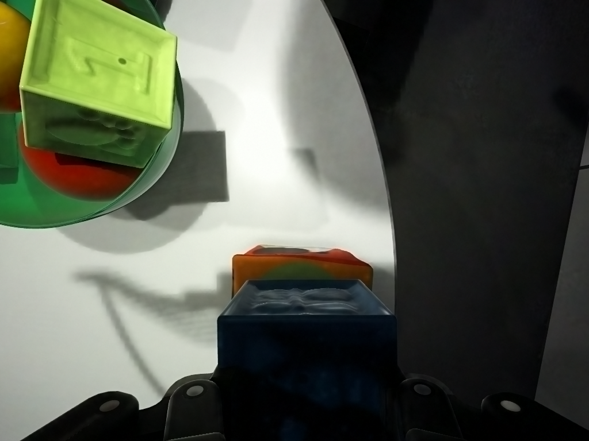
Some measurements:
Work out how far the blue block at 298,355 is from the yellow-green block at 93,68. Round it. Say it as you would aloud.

six inches

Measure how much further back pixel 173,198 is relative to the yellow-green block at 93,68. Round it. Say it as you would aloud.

five inches

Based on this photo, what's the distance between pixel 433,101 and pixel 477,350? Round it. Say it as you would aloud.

thirty-three inches

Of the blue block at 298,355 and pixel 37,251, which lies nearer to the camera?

the blue block at 298,355

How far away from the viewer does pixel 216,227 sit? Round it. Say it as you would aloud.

ten inches

